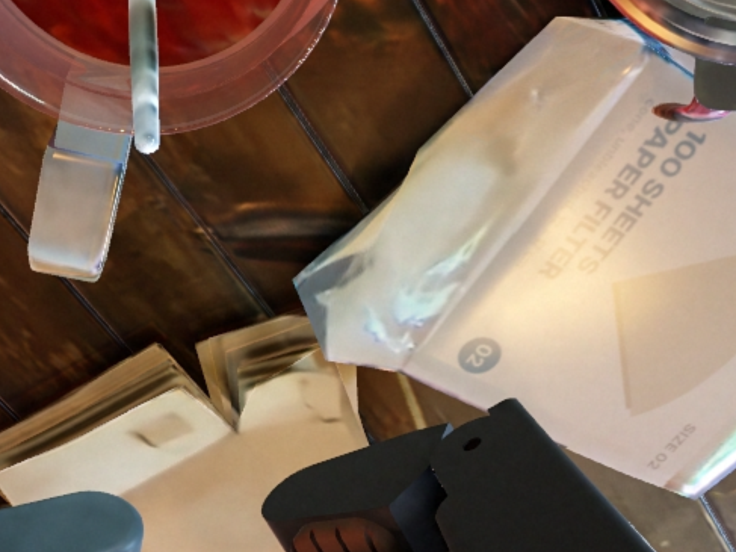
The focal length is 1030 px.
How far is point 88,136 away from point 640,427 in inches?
9.30

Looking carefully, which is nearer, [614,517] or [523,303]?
[614,517]

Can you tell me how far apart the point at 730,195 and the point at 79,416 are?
0.240m

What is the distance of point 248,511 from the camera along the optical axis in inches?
16.06

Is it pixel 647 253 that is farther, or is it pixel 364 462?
pixel 647 253

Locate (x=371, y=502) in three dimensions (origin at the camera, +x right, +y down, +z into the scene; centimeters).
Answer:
(0.0, 2.7, 12.4)

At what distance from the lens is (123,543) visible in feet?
0.425

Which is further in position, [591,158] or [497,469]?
[591,158]

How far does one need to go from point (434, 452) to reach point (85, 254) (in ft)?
0.450

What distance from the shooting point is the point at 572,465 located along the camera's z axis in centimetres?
11.0

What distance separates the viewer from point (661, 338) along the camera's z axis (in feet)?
1.175

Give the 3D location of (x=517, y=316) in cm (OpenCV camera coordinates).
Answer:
(5.0, 1.4, 34.8)

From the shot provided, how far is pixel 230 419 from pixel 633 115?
0.618 ft

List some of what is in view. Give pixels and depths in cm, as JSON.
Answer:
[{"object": "brown packaging", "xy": [120, 374], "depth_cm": 37.6}]

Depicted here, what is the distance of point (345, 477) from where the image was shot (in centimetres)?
13.3

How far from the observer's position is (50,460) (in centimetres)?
37.8

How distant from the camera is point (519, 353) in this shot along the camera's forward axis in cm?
35.5

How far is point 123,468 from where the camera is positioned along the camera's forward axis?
0.389 m
